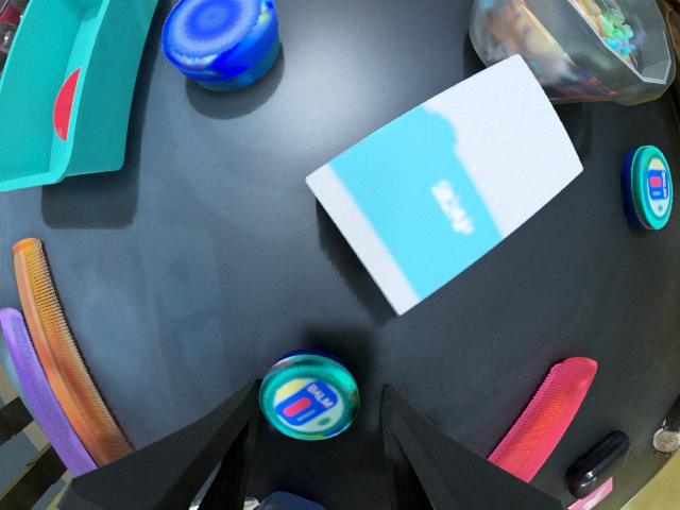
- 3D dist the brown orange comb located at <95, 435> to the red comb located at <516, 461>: 23.5 cm
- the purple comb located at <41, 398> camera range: 10.6 cm
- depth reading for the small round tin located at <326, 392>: 9.5 cm
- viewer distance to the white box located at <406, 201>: 6.2 cm
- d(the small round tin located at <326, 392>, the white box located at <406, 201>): 7.0 cm
